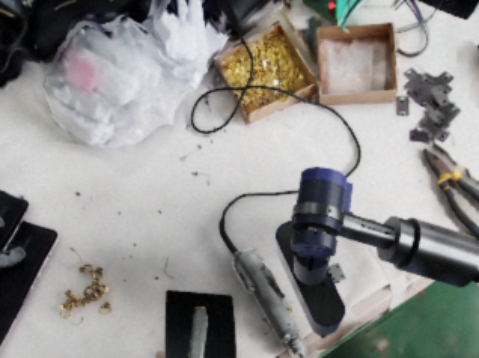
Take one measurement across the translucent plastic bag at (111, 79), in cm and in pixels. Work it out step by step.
Physical span ~ 34.3 cm
Edge pixels: (51, 112), (216, 25)
Span in pixels = sqrt((216 - 51)**2 + (112 - 25)**2) = 187 px
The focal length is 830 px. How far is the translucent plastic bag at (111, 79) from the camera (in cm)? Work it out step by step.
Depth = focal length * physical span / span in pixels = 830 * 34.3 / 187 = 152.2 cm
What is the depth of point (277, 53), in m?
1.56
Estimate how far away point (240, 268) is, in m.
1.36
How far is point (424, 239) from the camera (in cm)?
106.5
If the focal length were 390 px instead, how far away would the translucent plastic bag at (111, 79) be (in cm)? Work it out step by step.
Depth = focal length * physical span / span in pixels = 390 * 34.3 / 187 = 71.5 cm
